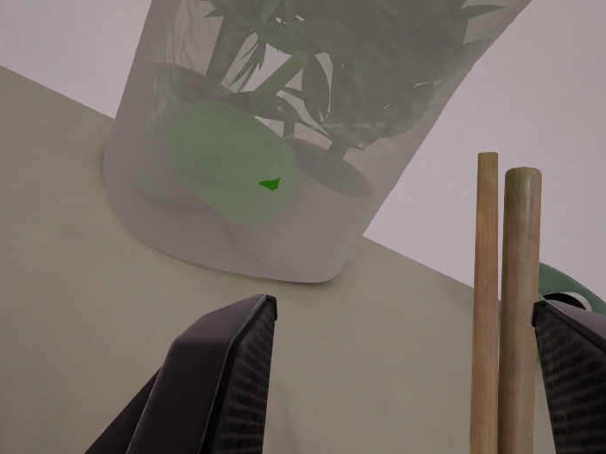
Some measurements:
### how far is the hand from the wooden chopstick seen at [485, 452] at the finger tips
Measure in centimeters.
Distance is 7.1 centimeters.

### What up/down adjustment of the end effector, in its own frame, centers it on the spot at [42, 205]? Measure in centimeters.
Go 11.9 centimeters down.

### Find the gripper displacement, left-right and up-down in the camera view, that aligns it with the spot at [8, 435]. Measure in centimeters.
15.6 centimeters left and 14.6 centimeters down.

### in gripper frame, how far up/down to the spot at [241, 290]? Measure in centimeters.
Go 18.9 centimeters down.

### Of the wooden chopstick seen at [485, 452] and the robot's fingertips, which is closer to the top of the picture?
The robot's fingertips are nearer the top of the picture than the wooden chopstick seen at [485, 452].

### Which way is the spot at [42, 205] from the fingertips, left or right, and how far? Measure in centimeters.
From here, 21.5 centimeters left.

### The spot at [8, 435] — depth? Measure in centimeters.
28.6 centimeters from the camera.

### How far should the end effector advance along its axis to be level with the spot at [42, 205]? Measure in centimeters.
About 30.8 centimeters, forward only.

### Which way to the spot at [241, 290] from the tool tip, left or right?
That's left.

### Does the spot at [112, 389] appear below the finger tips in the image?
Yes.

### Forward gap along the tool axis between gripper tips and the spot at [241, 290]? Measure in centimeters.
The spot at [241, 290] is 32.0 centimeters ahead.

